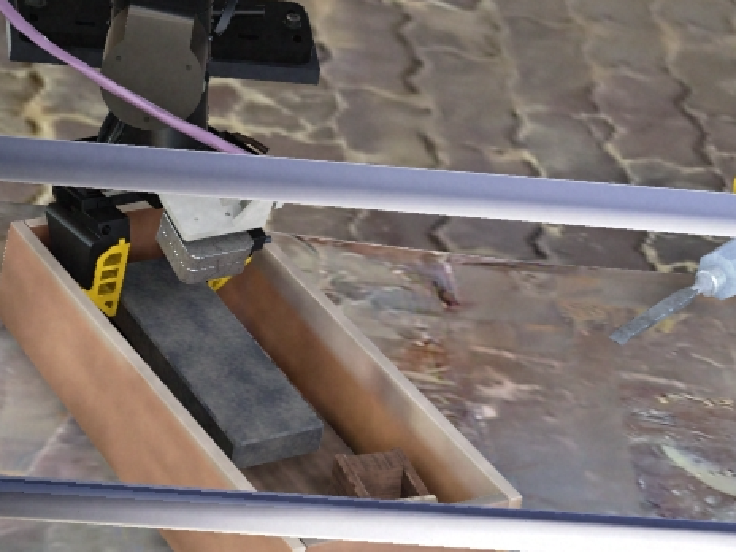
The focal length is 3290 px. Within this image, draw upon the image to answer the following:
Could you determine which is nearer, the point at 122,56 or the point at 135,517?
the point at 135,517

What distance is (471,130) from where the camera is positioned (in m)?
3.751

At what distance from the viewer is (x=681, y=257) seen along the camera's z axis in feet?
11.788

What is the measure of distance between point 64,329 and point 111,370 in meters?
0.059

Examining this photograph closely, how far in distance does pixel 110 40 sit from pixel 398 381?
24.8 centimetres

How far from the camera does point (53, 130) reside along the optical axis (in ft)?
11.785

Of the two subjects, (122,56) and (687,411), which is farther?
(687,411)

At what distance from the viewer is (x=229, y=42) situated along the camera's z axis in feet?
7.298

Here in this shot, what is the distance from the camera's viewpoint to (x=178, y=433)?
1773mm

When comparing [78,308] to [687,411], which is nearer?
[78,308]

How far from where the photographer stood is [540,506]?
6.165ft

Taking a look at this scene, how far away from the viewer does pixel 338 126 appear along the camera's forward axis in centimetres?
370.8

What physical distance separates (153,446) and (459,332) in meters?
0.284

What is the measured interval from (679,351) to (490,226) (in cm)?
155.0

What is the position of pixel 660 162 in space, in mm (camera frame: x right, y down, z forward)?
(335, -130, 3761)

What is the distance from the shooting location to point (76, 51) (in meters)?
2.201

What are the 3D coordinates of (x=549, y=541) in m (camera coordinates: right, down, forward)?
(0.045, 0.066, 0.815)
